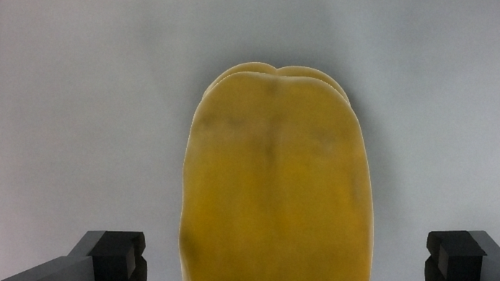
(1) how far is the yellow bell pepper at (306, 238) away from the gripper tips
[centimeters]
Solution: The yellow bell pepper is located 1.3 cm from the end effector's fingertips.
(2) how far is the surface at (143, 68) away from the gripper tips
[centimeters]
Solution: The surface at (143, 68) is located 9.6 cm from the end effector's fingertips.
(3) how far is the surface at (230, 45) away from the gripper tips
[centimeters]
Solution: The surface at (230, 45) is located 8.6 cm from the end effector's fingertips.
